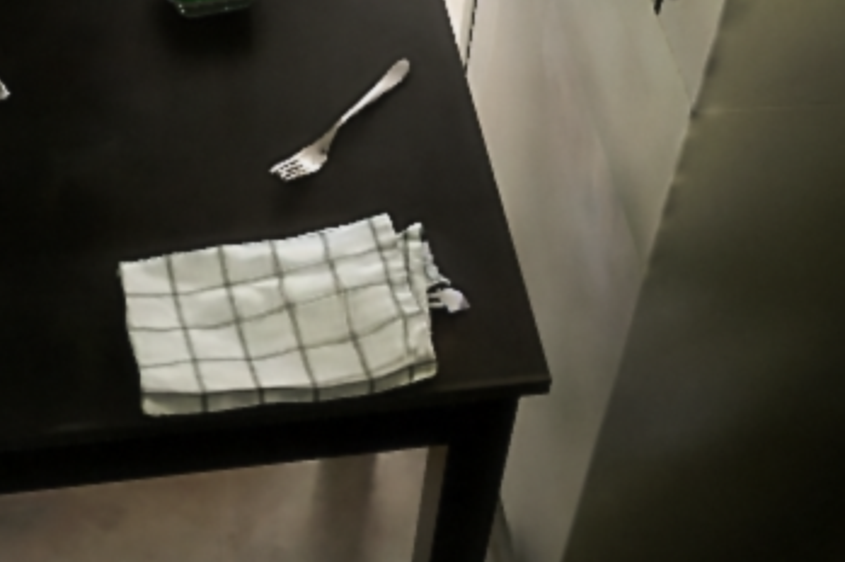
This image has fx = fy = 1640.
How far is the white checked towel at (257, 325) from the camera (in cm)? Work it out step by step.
Actual span ≈ 24.0 cm
Edge pixels: (133, 348), (452, 290)
Apparent span = √((452 − 133)² + (348 − 290)²) = 324 px
Distance from the camera = focal length × actual span / apparent span = 1640 × 24.0 / 324 = 121.5 cm
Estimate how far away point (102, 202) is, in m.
1.273
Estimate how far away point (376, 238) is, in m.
1.232
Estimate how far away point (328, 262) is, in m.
1.216
